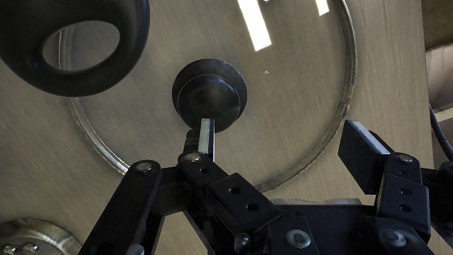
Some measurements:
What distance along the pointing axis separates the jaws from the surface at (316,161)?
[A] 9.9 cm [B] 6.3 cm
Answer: [A]
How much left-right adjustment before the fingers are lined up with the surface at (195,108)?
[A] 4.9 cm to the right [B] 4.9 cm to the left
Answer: [B]
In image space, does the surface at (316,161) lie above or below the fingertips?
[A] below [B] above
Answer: [A]
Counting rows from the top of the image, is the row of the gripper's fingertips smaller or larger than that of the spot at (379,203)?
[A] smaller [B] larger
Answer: [A]
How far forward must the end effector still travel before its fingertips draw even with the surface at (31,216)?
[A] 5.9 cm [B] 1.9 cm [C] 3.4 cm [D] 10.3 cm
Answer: [D]
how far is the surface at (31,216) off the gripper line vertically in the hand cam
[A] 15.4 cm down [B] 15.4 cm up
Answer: [A]
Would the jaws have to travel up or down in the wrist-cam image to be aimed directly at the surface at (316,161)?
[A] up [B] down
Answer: [B]
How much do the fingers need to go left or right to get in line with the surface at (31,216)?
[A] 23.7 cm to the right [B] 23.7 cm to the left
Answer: [B]
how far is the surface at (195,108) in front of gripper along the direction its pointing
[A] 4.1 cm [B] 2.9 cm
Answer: [A]
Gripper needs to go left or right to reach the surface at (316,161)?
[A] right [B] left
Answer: [A]
